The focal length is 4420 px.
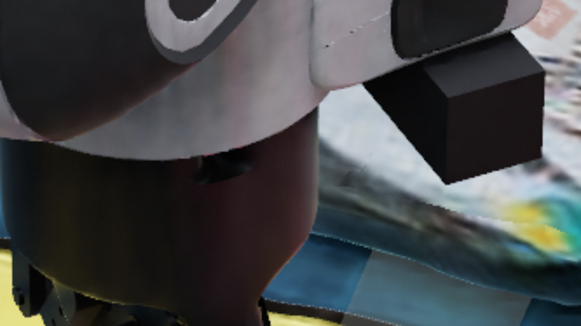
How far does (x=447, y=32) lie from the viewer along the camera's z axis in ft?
3.316

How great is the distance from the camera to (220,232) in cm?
100.8

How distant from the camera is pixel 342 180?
1337 millimetres

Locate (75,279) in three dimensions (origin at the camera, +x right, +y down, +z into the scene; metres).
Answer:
(-0.050, 0.027, 1.018)

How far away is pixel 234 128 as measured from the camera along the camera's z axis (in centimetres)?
98.3

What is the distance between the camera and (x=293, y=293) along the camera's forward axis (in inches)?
52.32

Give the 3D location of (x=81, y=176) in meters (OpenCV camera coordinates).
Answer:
(-0.047, 0.003, 0.999)

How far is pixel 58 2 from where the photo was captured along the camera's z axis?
0.851 m

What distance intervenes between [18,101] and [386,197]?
0.473 meters

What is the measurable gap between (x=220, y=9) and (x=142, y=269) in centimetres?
13.1

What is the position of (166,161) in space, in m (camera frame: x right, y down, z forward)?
(-0.028, 0.000, 0.992)

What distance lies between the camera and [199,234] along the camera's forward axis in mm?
1006

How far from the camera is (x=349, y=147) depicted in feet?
4.389

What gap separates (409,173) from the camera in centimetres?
133.0
